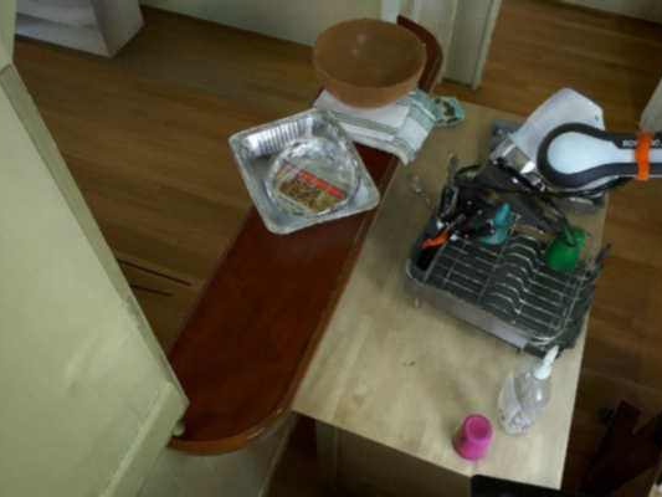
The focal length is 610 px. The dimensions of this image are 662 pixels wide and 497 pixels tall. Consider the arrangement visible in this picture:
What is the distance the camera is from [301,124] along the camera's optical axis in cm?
145.7

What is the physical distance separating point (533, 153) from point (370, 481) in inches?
47.36

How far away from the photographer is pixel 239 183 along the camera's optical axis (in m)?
2.822

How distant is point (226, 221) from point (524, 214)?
1873 millimetres

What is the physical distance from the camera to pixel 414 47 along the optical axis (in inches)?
60.57

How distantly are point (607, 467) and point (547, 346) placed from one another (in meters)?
0.690

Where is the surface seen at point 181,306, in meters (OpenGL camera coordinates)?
(-0.601, -0.233, -2.447)

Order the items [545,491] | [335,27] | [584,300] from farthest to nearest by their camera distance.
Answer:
[335,27] > [584,300] > [545,491]

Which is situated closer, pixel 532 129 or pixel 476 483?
pixel 476 483

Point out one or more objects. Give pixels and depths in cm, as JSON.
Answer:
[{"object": "round food container", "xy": [328, 179], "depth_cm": 138.1}, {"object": "pink cup", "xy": [475, 446], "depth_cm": 115.8}, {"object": "wooden bowl", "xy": [357, 50], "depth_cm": 160.1}, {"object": "clear pump bottle", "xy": [523, 403], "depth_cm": 111.0}]

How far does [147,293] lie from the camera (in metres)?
2.480

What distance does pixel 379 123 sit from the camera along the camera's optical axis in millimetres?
1507

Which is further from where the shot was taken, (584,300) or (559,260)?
(559,260)

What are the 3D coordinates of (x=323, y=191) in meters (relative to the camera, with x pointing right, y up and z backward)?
(-0.017, 0.127, -1.364)

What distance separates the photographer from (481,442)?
45.13 inches

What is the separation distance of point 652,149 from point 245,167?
827 millimetres

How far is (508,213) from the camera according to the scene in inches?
54.50

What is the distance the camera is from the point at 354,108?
1.541 metres
